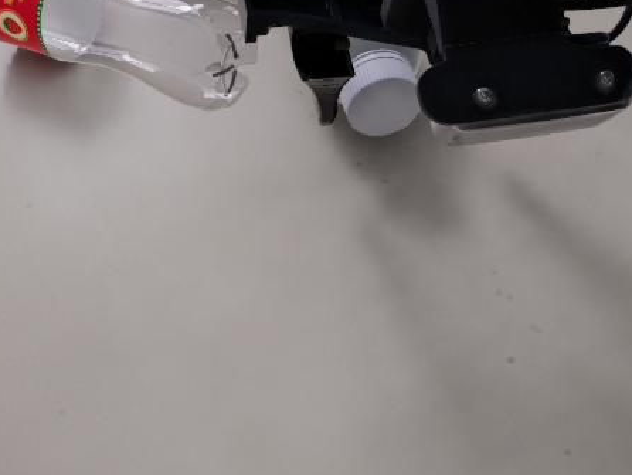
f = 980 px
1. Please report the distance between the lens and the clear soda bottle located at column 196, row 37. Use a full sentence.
The clear soda bottle located at column 196, row 37 has a depth from the camera of 501 mm.
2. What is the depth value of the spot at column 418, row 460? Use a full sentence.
Looking through the camera, the spot at column 418, row 460 is about 407 mm away.
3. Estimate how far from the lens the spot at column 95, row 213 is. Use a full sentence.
The range from the camera to the spot at column 95, row 213 is 501 mm.
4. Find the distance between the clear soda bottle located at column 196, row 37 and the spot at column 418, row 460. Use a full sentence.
The Euclidean distance from the clear soda bottle located at column 196, row 37 to the spot at column 418, row 460 measures 239 mm.
